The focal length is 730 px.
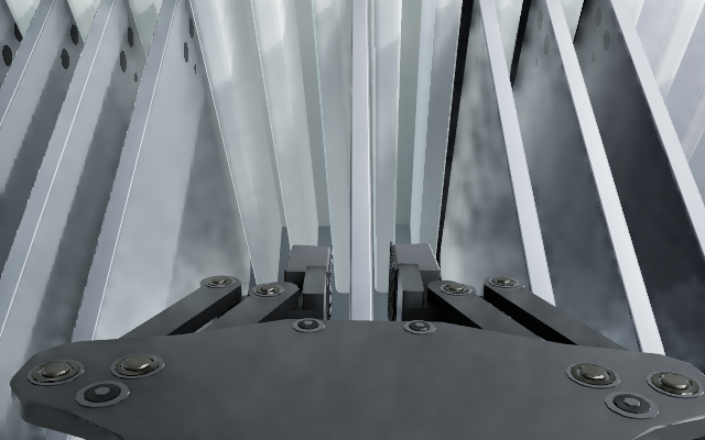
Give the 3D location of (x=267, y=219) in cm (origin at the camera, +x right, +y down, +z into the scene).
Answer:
(-4.5, 0.0, 39.0)

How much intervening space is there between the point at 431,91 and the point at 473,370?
22.1cm

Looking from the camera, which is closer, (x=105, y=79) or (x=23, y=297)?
(x=23, y=297)

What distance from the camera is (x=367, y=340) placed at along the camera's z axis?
0.343 ft

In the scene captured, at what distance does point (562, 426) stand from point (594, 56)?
23.0 centimetres

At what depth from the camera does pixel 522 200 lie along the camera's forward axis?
199 mm

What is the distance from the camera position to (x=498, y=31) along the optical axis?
0.246m

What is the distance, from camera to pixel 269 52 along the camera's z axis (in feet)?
0.941

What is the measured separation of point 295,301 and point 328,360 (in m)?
0.034

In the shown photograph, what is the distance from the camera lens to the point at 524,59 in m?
0.307

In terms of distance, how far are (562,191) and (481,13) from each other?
67mm

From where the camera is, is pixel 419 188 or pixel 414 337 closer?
pixel 414 337

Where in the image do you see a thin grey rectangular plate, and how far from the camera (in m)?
(364,267), 0.187 m

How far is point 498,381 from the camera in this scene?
0.094 metres

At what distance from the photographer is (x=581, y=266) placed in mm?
231

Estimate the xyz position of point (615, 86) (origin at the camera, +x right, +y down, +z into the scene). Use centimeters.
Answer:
(9.4, -4.8, 26.3)

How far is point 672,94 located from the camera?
1.087 ft

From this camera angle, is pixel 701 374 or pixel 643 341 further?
pixel 643 341
